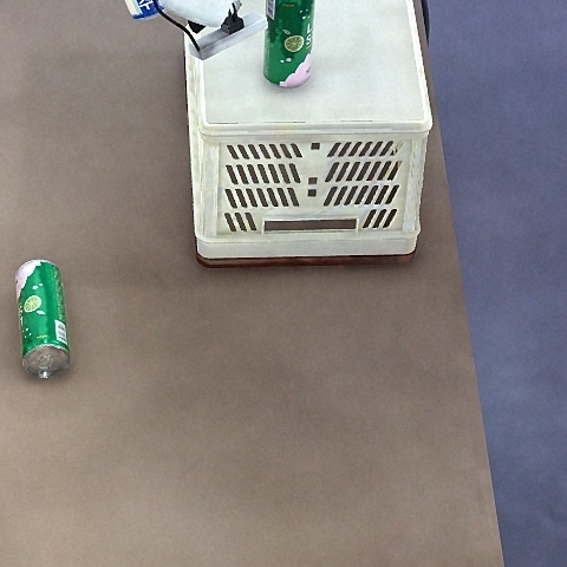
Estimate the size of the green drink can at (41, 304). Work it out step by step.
Physical size ~ 13.6 cm
Edge pixels: (38, 259), (48, 377)
Size in pixels = sqrt((48 - 38)**2 + (377 - 259)**2) = 118 px
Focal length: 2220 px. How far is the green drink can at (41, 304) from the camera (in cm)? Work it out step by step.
Distance = focal length * physical size / size in pixels = 2220 * 13.6 / 118 = 255.9 cm
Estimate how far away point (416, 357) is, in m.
2.42
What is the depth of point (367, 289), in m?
2.49
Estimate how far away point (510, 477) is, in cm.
343.4
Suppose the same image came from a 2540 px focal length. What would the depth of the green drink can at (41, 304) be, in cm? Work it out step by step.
Distance = focal length * physical size / size in pixels = 2540 * 13.6 / 118 = 292.7 cm
